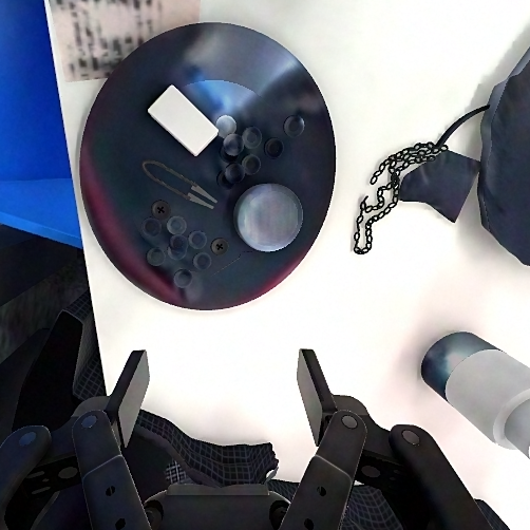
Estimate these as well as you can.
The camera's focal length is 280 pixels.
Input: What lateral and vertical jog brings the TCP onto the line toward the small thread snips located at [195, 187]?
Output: Needs 2.9 centimetres left and 7.4 centimetres up to point at the small thread snips located at [195, 187].
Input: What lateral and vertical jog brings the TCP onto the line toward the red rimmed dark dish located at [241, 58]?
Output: Needs 1.3 centimetres right and 18.2 centimetres up to point at the red rimmed dark dish located at [241, 58].
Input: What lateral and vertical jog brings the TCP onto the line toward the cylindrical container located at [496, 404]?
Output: Needs 26.4 centimetres right and 12.6 centimetres down to point at the cylindrical container located at [496, 404].
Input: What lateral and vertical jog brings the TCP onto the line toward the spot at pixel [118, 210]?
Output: Needs 10.4 centimetres left and 5.3 centimetres up to point at the spot at pixel [118, 210].
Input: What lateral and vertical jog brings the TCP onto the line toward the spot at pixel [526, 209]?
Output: Needs 28.7 centimetres right and 5.4 centimetres up to point at the spot at pixel [526, 209].
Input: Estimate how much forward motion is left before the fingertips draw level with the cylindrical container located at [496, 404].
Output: Around 7.4 centimetres forward.
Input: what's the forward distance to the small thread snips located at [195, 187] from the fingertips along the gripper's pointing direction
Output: It's 14.3 centimetres.
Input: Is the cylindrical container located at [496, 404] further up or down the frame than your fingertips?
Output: The cylindrical container located at [496, 404] is further down in the frame.
